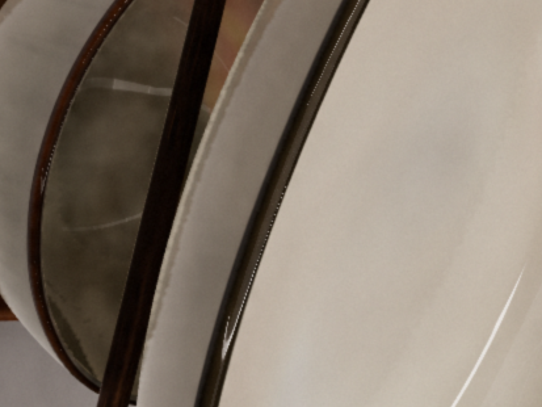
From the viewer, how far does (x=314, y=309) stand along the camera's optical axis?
125mm

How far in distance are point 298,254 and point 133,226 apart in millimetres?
123

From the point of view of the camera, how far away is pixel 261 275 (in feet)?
0.358

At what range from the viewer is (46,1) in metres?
0.146

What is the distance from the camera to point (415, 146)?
13.3cm

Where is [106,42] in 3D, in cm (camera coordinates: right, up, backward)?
(-4.3, 4.3, -21.0)

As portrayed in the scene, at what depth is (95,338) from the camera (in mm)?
198

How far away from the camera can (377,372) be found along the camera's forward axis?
153mm

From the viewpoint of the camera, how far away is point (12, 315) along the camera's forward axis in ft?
0.697

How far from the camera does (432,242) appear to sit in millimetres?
151

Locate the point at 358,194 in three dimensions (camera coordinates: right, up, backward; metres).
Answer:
(0.013, 0.001, -0.124)

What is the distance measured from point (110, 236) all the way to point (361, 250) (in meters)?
0.112

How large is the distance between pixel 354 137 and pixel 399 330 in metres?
0.051

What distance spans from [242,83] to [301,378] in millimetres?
70

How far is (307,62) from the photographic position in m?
0.064

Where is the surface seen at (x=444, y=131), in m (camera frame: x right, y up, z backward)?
(0.029, 0.012, -0.140)
